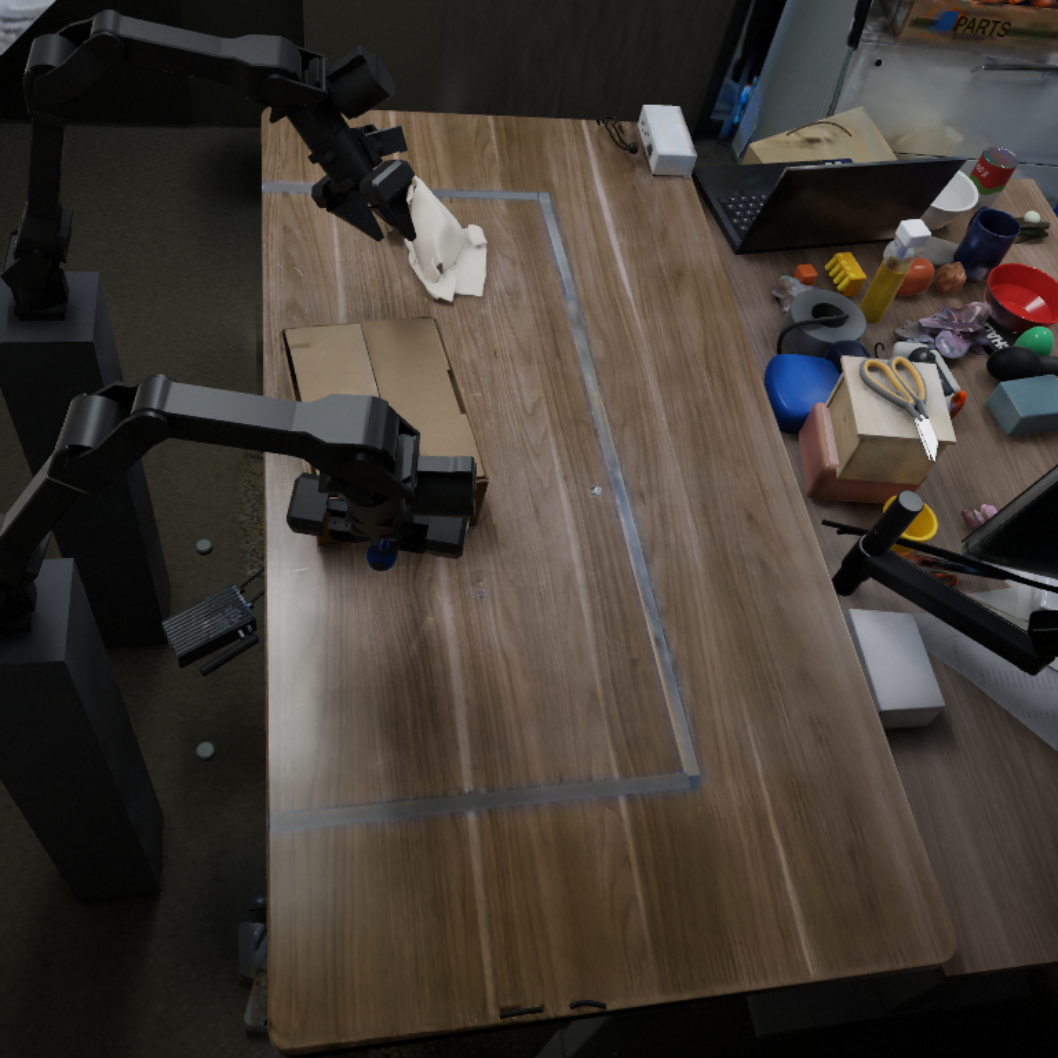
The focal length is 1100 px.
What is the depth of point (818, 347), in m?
1.801
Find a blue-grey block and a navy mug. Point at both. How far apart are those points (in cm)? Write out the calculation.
Blue-grey block: at (1015, 407), depth ~ 177.1 cm
Navy mug: at (985, 243), depth ~ 194.1 cm
Difference across the image ~ 30.8 cm
Depth difference = 194.1 - 177.1 = 17.0 cm
Total distance = sqrt(difference across the image**2 + depth difference**2) = sqrt(30.8**2 + 17.0**2) = 35.2 cm
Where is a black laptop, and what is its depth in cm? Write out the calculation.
Position in the image: (794, 214)
Edge pixels: (711, 211), (936, 197)
Size in the image = sqrt((936 - 711)**2 + (211 - 197)**2) = 225 px
Physical size ~ 39.1 cm
Distance from the camera = focal length * physical size / size in the image = 1100 * 39.1 / 225 = 191.2 cm
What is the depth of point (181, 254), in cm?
287.3
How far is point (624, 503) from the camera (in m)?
1.500
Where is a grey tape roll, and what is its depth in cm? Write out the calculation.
Position in the image: (814, 314)
Edge pixels: (782, 321), (866, 326)
Size in the image = sqrt((866 - 782)**2 + (326 - 321)**2) = 84 px
Physical size ~ 13.5 cm
Distance from the camera = focal length * physical size / size in the image = 1100 * 13.5 / 84 = 176.8 cm
